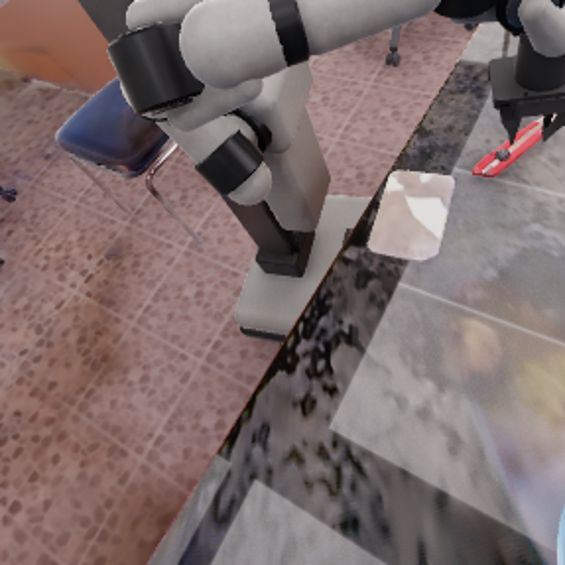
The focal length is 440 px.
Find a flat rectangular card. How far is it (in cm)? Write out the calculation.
Pixel: (422, 201)
Edges: (380, 206), (446, 222)
Span in the image = sqrt((446 - 380)^2 + (222 - 206)^2) = 68 px
Real span: about 10.2 cm
Depth = focal length * real span / span in the image = 440 * 10.2 / 68 = 66.0 cm
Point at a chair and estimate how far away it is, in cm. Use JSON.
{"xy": [111, 126], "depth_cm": 139.0}
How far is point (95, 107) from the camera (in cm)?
146.3
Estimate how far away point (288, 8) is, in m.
0.353
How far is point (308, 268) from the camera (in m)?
1.295
